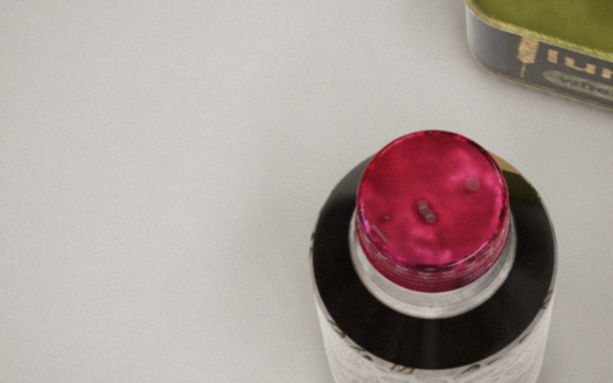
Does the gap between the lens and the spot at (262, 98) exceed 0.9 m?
No.
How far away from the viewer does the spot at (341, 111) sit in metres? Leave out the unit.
0.644
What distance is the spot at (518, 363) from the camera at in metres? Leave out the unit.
0.543
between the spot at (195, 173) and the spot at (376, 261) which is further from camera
spot at (195, 173)
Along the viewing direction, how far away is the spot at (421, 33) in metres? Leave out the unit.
0.651
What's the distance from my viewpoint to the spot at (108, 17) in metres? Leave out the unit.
0.661
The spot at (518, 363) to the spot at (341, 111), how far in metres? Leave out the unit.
0.132
